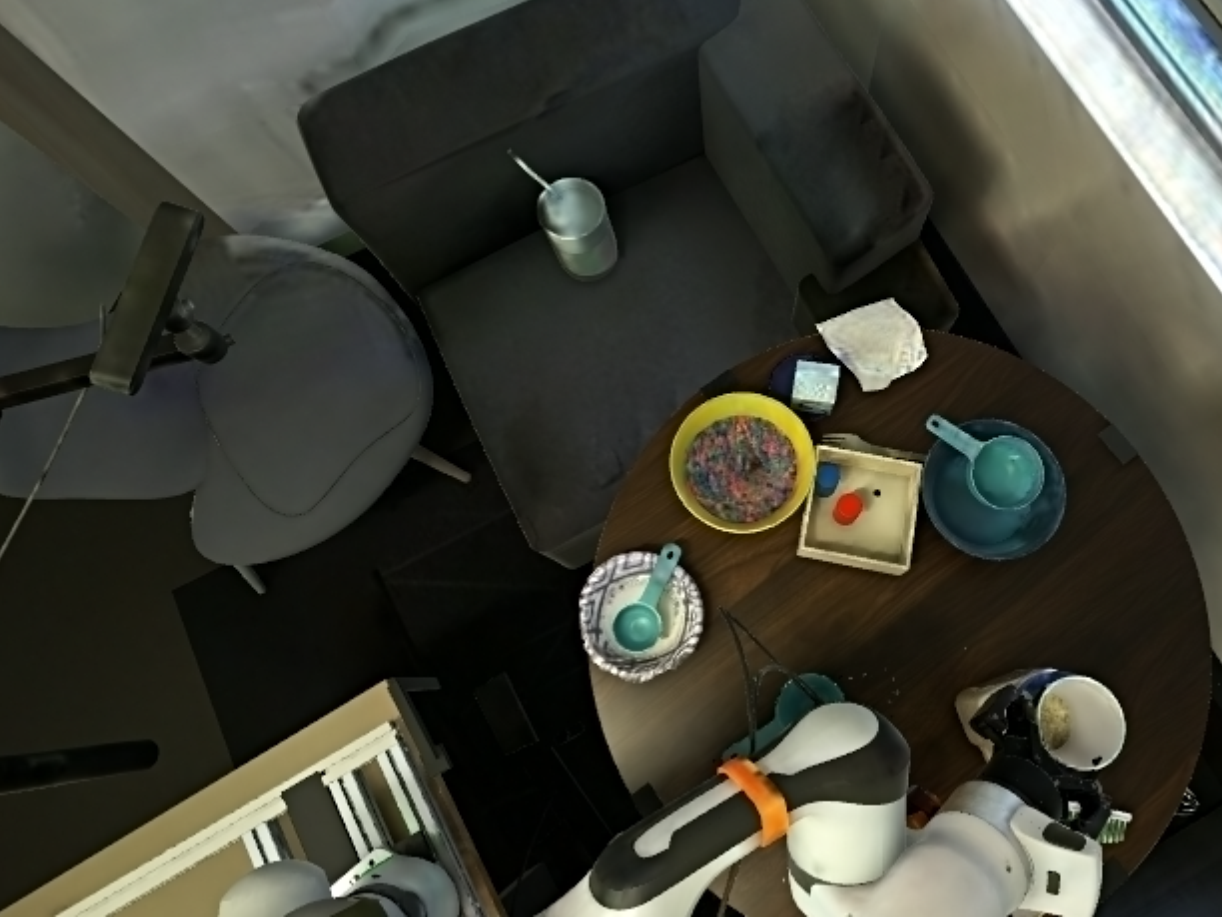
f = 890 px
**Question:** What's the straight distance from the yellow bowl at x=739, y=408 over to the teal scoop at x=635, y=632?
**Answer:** 305 mm

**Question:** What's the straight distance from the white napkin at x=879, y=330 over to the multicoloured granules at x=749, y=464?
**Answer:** 258 mm

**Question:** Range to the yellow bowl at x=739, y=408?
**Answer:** 1127 mm

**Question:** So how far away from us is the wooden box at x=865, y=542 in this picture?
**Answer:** 1118 mm

